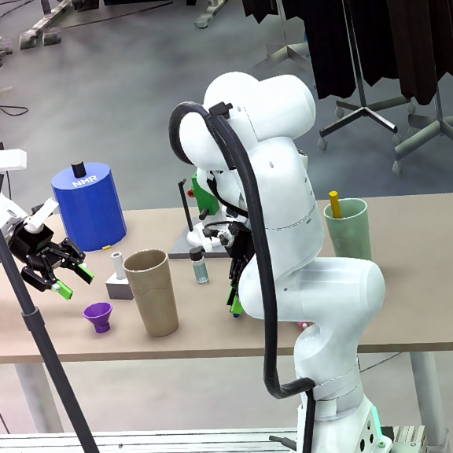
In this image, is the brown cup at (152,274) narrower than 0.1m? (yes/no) Yes
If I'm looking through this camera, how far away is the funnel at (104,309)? 2.83m
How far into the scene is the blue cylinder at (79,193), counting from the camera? 3.08m
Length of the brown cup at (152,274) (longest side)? 0.18m
